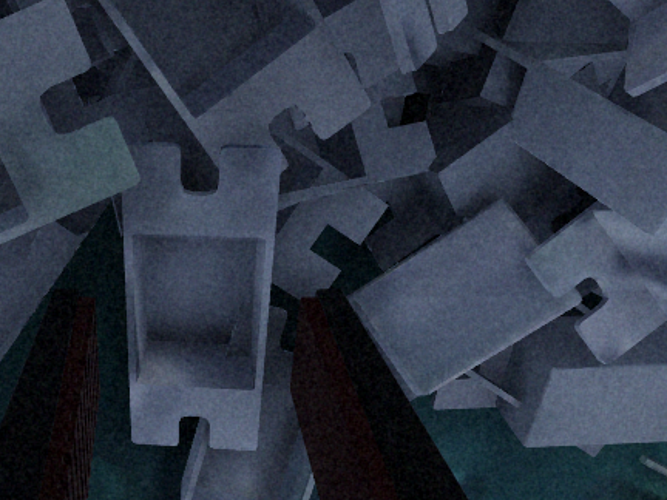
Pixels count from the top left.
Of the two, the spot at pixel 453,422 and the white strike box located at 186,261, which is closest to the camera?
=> white strike box located at 186,261
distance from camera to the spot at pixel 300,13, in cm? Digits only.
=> 10.5
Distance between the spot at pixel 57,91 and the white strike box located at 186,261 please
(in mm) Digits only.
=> 39
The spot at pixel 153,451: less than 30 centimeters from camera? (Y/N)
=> Y
